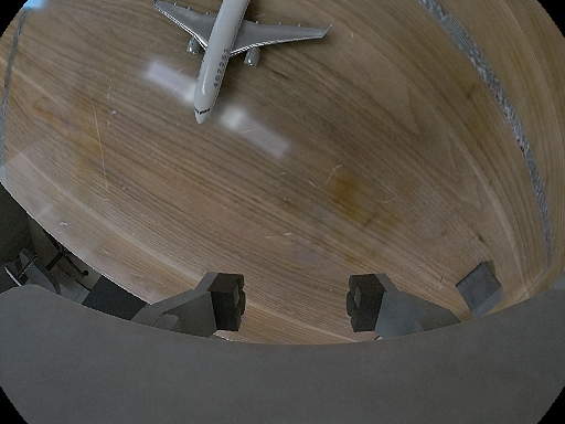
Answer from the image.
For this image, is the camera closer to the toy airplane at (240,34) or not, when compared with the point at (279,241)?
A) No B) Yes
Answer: B
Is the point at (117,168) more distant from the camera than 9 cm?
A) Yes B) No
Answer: A
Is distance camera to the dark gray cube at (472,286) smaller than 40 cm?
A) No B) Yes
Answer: B
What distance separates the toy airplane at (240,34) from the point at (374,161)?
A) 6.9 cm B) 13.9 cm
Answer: B
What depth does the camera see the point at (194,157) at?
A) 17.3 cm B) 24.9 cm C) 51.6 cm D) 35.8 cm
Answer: A
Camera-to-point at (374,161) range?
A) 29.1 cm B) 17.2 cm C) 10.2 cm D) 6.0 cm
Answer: B
